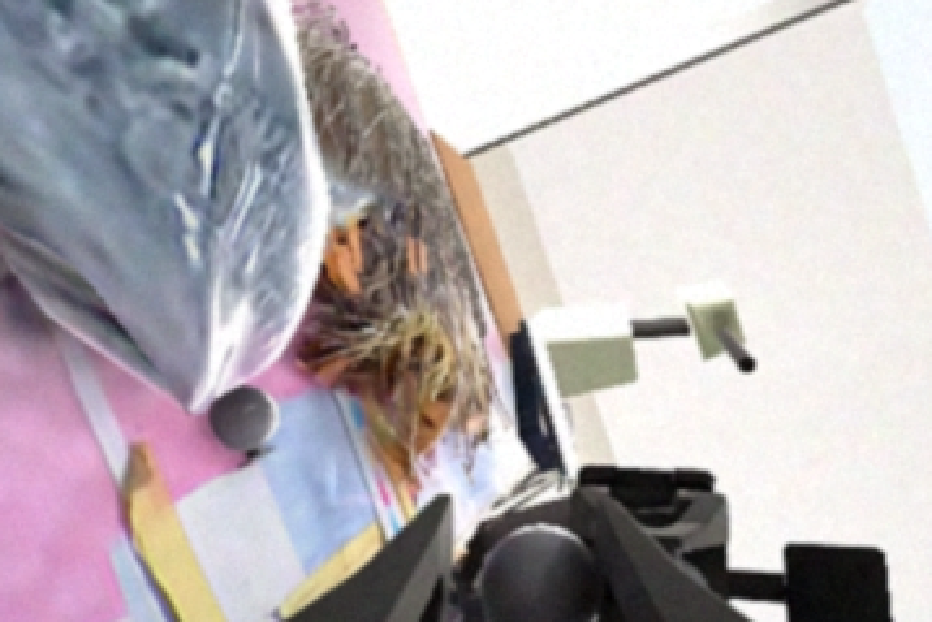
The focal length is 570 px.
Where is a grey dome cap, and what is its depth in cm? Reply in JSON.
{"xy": [545, 563], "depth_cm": 10.5}
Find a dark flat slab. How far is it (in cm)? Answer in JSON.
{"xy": [521, 394], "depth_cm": 57.0}
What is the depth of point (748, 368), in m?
1.100
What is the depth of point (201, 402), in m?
0.145
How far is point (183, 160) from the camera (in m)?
0.137
